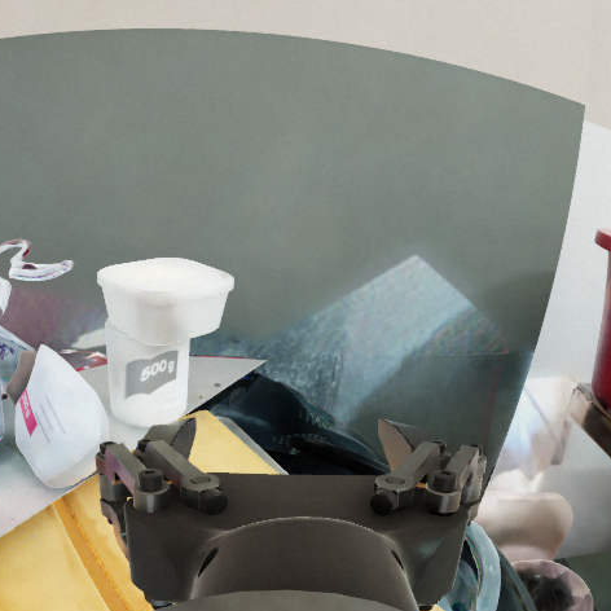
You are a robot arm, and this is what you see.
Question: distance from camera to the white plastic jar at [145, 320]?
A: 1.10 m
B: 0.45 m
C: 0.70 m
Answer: B

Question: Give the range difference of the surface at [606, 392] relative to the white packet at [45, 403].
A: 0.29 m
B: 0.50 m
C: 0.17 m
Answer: A

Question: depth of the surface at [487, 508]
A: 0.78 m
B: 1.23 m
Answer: B

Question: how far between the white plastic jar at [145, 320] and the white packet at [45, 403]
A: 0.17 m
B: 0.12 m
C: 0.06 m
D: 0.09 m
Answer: B

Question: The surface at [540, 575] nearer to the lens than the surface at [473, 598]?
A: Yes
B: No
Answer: B

